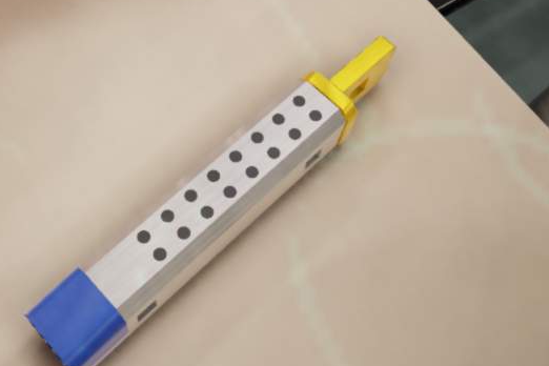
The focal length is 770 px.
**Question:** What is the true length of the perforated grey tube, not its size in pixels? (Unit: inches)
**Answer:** Roughly 3.5 in.

